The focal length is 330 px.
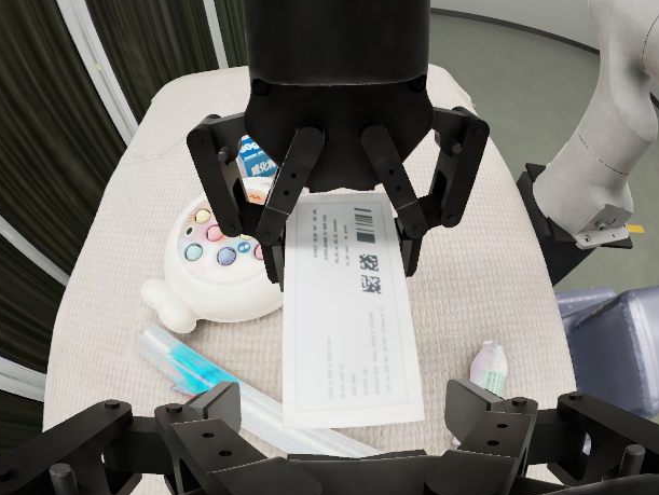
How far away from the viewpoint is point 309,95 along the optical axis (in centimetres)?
12.1

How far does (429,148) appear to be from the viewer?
1.737 feet

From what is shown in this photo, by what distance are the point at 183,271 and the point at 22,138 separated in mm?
827

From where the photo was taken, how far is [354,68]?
92 mm

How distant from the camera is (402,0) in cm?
8.1

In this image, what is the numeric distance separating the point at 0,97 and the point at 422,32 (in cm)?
104.0

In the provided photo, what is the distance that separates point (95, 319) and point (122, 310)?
0.051 m

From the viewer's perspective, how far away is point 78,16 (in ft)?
1.727

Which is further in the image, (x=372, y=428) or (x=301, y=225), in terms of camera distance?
(x=372, y=428)

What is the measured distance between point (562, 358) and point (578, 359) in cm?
19.0

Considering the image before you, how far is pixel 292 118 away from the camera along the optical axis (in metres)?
0.127

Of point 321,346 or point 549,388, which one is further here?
point 549,388

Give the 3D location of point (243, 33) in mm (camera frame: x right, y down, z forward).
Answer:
(-366, -909, 1143)

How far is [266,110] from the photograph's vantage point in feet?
0.406

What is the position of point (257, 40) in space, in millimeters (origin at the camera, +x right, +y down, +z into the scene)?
(-25, -72, 95)

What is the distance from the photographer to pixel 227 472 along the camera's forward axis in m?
0.038

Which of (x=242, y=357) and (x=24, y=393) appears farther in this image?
(x=24, y=393)

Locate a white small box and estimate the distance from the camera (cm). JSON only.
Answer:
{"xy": [328, 284], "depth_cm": 15.9}
